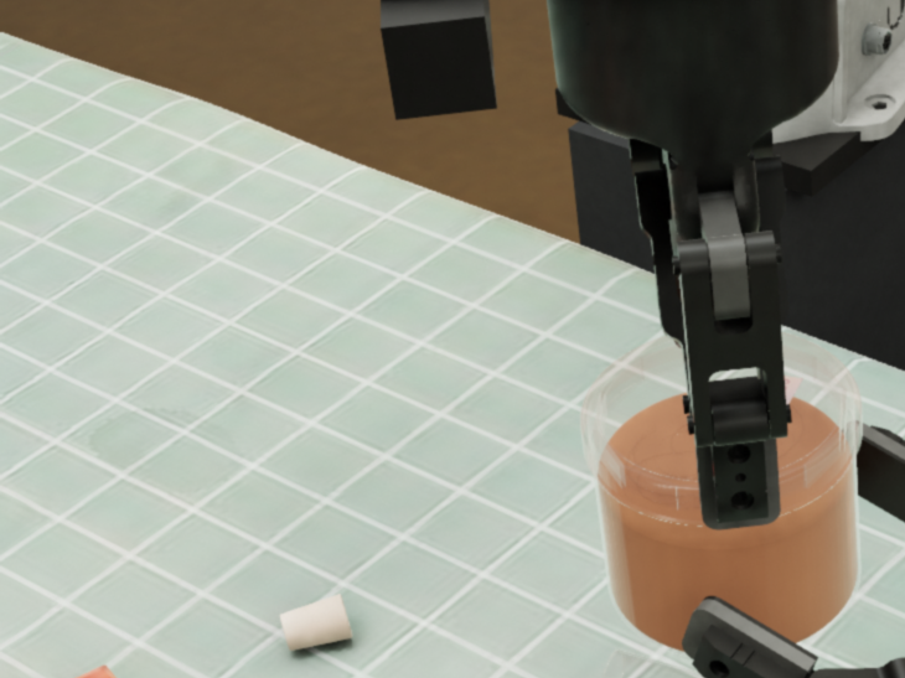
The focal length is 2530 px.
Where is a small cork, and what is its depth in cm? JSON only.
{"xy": [327, 611], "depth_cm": 105.8}
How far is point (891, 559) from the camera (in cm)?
108.4
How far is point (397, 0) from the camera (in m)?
0.61
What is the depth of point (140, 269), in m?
1.31
